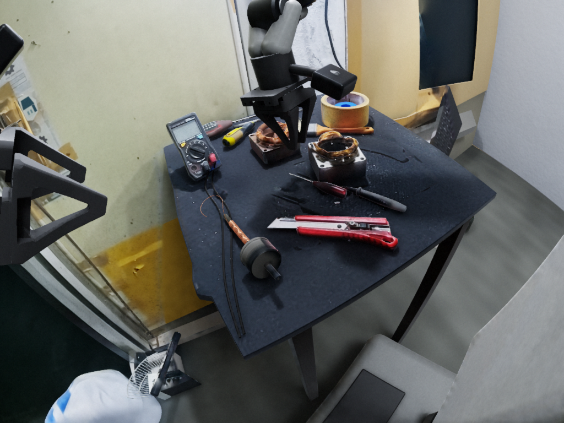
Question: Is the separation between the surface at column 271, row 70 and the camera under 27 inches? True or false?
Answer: true

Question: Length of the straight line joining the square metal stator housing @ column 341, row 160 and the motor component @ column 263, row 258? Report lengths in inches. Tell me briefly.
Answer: Just about 8.1 inches.

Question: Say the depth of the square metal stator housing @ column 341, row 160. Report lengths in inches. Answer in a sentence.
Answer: That's 17.4 inches.

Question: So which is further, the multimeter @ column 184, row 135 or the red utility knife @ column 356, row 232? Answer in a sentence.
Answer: It would be the multimeter.

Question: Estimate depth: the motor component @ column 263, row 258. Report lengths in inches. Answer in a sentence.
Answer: It's 13.2 inches away.

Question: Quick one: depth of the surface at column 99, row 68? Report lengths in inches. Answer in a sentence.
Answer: The depth is 18.4 inches.

